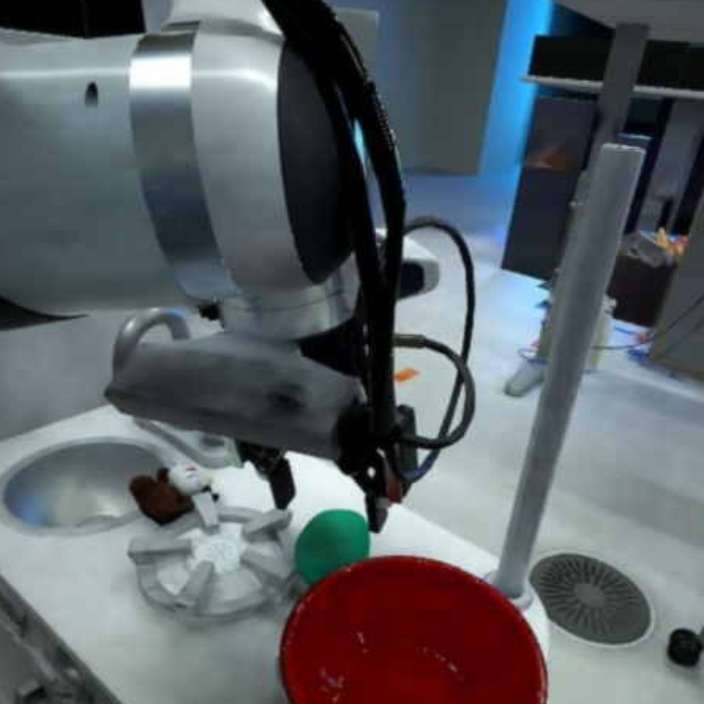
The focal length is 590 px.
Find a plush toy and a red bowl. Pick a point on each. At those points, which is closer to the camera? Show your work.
Plush toy: at (166, 509), depth ~ 51.7 cm
Red bowl: at (426, 668), depth ~ 40.1 cm
Comparison: 40.1 < 51.7
Closer to the camera: red bowl
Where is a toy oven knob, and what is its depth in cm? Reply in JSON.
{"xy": [68, 687], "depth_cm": 44.2}
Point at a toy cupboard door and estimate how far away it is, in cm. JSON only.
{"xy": [5, 684], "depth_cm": 62.9}
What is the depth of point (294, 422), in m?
0.268
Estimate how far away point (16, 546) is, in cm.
49.6
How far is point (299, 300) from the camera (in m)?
0.308
